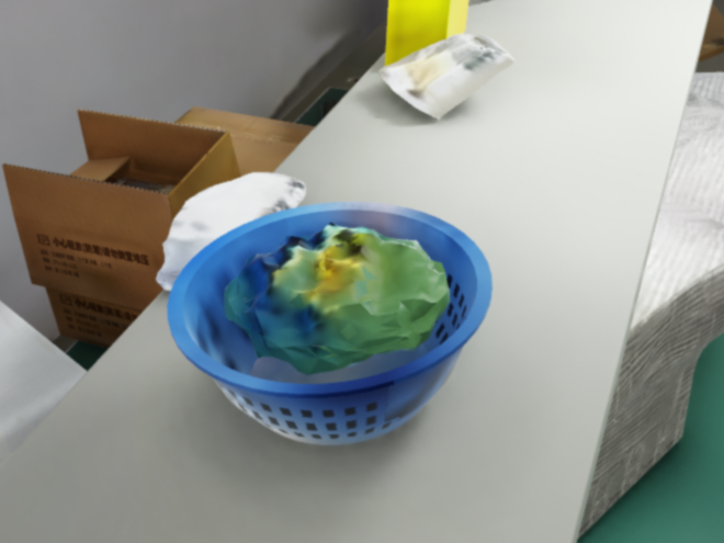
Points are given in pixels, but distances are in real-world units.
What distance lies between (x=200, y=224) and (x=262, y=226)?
0.12 m

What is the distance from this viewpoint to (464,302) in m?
0.62

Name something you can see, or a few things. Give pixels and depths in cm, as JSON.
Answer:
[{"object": "white package", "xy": [456, 58], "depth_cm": 97.1}]

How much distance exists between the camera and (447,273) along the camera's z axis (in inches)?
25.58

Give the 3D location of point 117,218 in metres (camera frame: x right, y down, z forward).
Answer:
(-0.321, -0.069, 1.263)

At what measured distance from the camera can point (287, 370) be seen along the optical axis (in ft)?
2.13

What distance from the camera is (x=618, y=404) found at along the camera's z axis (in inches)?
39.55

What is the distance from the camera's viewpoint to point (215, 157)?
129.7cm

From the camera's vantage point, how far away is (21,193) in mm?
1304

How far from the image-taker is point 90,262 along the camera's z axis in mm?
1328

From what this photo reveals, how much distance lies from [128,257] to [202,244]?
0.58 m

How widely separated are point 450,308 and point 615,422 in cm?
48.4

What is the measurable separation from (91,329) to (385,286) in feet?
3.03

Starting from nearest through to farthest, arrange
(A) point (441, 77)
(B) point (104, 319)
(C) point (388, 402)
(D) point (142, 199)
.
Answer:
(C) point (388, 402), (A) point (441, 77), (D) point (142, 199), (B) point (104, 319)

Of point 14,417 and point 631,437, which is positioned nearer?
point 14,417

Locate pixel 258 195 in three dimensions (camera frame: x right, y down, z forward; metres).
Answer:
(-0.084, -0.061, 0.781)

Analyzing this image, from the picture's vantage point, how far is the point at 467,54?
0.96m

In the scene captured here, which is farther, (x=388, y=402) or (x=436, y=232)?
(x=436, y=232)
